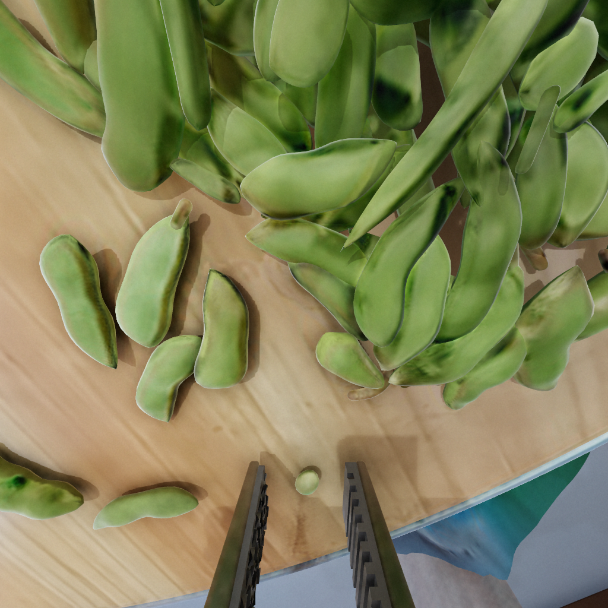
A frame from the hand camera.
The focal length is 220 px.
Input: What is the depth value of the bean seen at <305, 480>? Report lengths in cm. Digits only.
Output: 8.2
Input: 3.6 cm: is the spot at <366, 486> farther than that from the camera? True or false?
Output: True.
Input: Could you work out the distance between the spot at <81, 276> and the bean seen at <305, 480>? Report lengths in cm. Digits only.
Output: 10.0
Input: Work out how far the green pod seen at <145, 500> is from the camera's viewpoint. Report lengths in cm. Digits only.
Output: 8.4
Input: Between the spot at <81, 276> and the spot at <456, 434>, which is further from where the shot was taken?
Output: spot at <456, 434>
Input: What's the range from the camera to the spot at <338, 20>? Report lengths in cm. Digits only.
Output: 3.2
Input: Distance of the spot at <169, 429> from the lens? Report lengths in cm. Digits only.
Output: 8.5
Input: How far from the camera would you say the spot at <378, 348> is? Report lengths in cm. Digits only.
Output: 6.6
